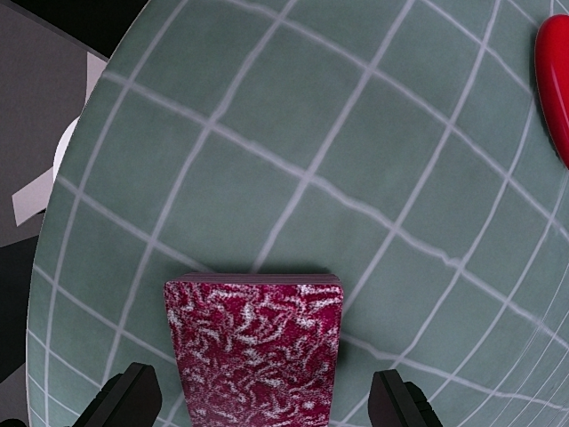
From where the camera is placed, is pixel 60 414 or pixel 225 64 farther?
pixel 60 414

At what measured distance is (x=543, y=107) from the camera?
90 millimetres

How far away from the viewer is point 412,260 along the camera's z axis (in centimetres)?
10.3

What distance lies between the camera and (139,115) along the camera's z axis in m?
0.09

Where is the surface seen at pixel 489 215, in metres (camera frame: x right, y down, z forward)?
(0.088, 0.001, 0.102)

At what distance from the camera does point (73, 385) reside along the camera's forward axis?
110 millimetres

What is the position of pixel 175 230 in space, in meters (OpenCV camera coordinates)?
(-0.039, 0.006, 0.098)

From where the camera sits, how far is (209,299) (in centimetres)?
8.5

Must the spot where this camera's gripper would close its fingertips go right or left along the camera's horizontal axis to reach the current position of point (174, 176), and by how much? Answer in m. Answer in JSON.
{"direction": "left", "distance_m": 0.030}

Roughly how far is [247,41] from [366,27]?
1.78 inches

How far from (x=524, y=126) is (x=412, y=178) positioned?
0.07 m

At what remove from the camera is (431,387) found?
0.11m

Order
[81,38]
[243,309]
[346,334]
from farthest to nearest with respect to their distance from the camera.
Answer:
[81,38] → [346,334] → [243,309]

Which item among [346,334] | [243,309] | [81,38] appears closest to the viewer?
[243,309]

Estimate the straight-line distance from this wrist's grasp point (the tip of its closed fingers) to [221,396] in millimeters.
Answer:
18

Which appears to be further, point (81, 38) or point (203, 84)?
point (81, 38)

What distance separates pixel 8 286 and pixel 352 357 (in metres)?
0.48

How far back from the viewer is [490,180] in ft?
0.33

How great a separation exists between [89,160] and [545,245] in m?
0.21

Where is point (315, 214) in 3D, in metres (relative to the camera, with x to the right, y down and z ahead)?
(0.011, 0.000, 0.099)

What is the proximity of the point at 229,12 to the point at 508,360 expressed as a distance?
0.695 feet

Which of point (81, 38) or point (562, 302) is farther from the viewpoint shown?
point (81, 38)

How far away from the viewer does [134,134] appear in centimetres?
9.2

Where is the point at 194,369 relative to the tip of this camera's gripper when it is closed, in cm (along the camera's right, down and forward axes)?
(-2.5, -0.5, 0.2)

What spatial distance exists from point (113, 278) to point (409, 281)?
12.0 centimetres

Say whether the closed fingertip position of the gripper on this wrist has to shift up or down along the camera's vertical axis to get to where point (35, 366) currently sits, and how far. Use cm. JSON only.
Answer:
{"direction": "down", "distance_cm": 3.2}

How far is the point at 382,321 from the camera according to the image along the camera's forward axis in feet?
0.35
